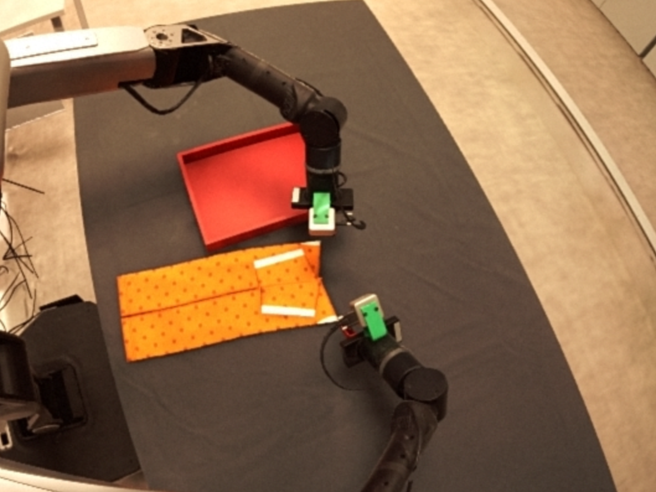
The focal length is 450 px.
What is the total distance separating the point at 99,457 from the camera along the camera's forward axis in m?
1.154

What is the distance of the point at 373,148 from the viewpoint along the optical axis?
40.69 inches

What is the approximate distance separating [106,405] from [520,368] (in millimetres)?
1177

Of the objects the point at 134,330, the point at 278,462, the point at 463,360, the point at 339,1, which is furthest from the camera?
the point at 339,1

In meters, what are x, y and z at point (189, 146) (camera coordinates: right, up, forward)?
(-0.311, 0.224, 0.966)

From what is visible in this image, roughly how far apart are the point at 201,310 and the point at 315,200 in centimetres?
29.7

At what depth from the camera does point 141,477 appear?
1410 millimetres

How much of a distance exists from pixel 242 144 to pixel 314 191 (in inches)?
11.67

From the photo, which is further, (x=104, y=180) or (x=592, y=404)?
(x=592, y=404)

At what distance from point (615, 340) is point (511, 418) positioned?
154.4 cm

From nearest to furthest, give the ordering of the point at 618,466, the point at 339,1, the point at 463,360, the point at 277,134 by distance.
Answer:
the point at 463,360
the point at 277,134
the point at 339,1
the point at 618,466

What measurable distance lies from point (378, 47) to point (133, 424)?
3.646 ft

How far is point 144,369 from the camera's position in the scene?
760mm

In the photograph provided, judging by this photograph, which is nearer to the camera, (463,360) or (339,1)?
(463,360)

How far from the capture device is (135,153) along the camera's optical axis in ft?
3.089

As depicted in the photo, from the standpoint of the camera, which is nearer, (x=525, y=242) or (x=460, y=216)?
(x=460, y=216)

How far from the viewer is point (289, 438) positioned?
750 millimetres

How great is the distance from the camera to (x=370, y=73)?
1.137m

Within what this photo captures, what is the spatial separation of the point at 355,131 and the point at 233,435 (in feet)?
2.348

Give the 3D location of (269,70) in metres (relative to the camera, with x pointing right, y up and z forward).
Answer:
(-0.090, 0.271, 0.658)

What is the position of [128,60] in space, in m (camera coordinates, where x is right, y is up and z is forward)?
(-0.281, 0.264, 0.559)

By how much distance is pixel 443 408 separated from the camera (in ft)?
1.900

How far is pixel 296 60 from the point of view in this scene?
1122 mm
